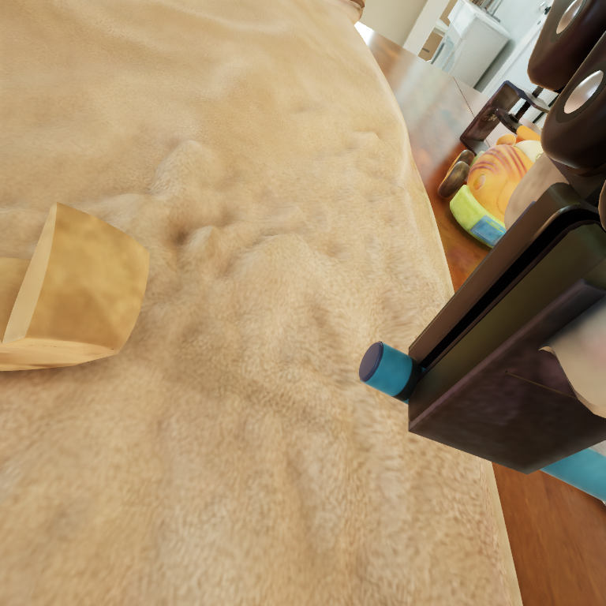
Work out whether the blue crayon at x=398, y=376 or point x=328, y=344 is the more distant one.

point x=328, y=344

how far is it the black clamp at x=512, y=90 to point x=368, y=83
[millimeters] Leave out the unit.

169

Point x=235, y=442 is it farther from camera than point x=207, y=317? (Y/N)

N

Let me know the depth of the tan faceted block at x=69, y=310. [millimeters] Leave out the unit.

66

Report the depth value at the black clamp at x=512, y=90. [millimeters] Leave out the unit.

383

